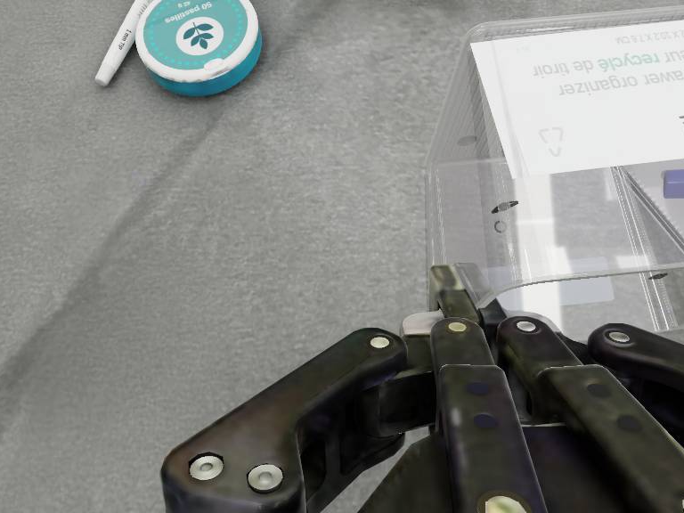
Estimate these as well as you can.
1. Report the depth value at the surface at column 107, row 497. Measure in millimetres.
~272 millimetres
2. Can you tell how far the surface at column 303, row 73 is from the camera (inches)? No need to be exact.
~14 inches
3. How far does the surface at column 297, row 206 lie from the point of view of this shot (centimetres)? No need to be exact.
~32 centimetres
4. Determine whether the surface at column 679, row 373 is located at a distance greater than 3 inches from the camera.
yes
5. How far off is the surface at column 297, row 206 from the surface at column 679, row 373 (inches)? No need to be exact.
~9 inches
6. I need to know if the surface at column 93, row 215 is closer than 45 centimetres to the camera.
yes
